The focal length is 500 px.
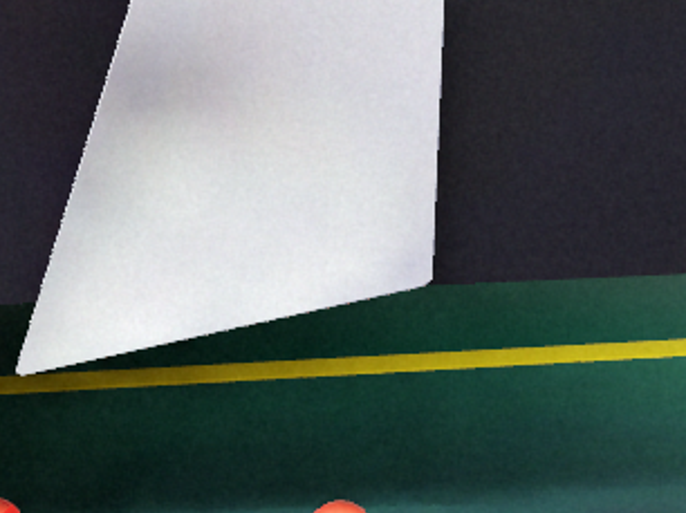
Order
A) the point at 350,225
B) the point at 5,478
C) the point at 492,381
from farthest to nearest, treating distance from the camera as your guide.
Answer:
the point at 492,381, the point at 5,478, the point at 350,225

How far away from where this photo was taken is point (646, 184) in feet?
0.394

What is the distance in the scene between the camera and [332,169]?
0.372ft

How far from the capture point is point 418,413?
55.3 cm

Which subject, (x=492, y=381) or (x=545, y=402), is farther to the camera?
(x=492, y=381)

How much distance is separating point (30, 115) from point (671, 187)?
151 mm

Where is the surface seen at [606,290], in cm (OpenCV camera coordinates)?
(43.2, 5.5, 77.9)

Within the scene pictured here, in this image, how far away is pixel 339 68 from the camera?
0.343ft

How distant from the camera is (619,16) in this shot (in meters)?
0.105

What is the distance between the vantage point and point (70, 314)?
0.434ft

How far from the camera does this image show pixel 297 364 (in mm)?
642

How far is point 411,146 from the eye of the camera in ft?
0.363

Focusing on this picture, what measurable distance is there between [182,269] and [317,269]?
0.108 ft

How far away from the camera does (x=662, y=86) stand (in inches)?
4.35

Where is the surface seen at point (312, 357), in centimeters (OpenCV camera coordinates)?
(-3.7, 13.2, 65.3)

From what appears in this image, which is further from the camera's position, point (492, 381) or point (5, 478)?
point (492, 381)

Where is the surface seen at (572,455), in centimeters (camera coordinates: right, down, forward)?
(23.4, 20.2, 48.3)

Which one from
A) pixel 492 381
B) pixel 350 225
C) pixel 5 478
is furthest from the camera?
pixel 492 381

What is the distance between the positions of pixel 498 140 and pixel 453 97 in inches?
0.59

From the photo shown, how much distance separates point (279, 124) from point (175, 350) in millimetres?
630

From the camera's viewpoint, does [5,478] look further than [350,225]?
Yes

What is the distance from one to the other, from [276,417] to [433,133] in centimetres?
50.6

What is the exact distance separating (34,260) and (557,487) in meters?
0.478
